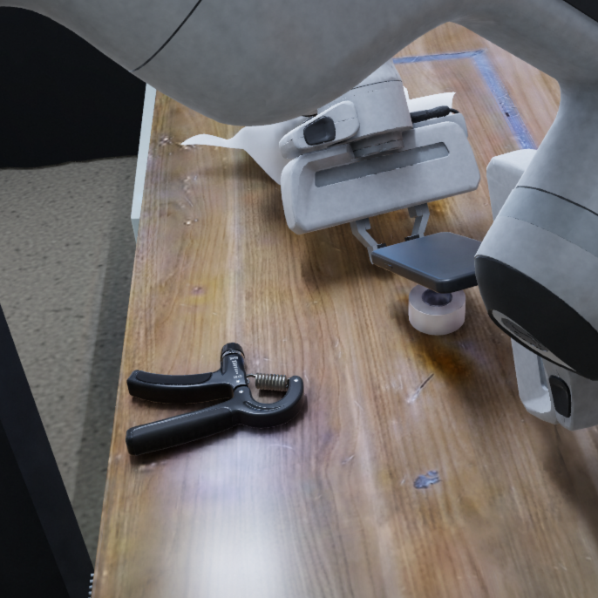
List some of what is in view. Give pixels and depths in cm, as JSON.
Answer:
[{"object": "black phone", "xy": [447, 266], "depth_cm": 79.5}, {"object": "black hand grip exerciser", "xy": [292, 404], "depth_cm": 81.1}]

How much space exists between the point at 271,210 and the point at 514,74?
1.448 ft

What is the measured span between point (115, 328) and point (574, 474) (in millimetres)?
1706

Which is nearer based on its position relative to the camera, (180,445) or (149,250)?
(180,445)

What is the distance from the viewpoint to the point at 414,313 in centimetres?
89.0

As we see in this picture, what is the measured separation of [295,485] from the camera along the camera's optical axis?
0.763 meters

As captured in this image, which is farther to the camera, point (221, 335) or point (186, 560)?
point (221, 335)

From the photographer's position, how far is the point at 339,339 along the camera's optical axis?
0.898 metres

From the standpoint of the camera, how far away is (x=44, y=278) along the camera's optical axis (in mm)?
2505

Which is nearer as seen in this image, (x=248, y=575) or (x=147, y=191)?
(x=248, y=575)

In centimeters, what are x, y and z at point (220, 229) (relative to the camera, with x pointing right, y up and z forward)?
(-8.5, 7.6, 105.7)

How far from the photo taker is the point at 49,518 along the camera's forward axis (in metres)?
1.470

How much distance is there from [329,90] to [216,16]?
0.208 ft

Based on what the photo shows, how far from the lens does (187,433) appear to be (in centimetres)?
79.6

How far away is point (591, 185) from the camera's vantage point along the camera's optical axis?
1.627ft

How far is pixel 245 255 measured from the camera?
3.331ft

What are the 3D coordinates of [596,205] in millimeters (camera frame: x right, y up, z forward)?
(154, 49, 493)

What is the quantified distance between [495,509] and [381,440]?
0.373 feet
